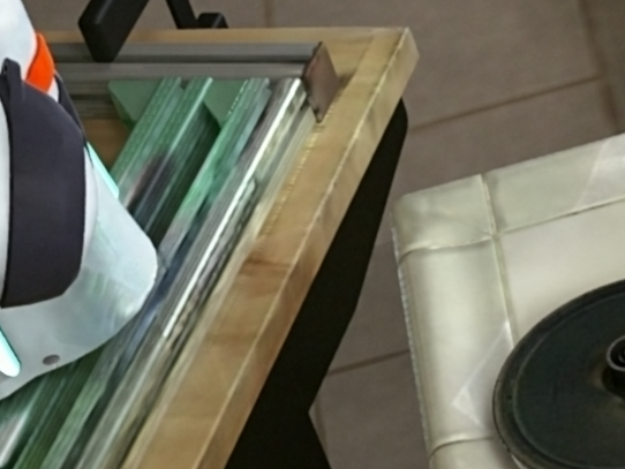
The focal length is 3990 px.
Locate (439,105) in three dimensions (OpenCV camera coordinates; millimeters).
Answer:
(120, -122, 3765)

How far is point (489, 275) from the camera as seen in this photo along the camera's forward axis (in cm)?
209.7

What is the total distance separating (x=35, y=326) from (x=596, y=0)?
60.95 inches

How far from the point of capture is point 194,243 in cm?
245.0

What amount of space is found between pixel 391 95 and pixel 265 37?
110 millimetres

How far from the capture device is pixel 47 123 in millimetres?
1944

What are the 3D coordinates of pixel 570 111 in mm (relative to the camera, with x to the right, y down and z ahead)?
(239, -114, 3701)

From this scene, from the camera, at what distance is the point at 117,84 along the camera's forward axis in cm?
260.3

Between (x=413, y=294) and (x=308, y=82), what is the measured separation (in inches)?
18.70

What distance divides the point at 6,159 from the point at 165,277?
20.41 inches

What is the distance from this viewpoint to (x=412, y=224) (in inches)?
84.25

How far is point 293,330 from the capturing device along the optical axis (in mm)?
2495

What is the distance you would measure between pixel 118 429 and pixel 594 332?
42.6 centimetres

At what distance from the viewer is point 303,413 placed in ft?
8.201

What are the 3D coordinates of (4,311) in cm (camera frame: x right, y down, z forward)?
(-18.0, 4.5, 234.6)

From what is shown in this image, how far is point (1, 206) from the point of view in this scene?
6.310ft

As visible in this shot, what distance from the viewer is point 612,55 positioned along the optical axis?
3745 mm
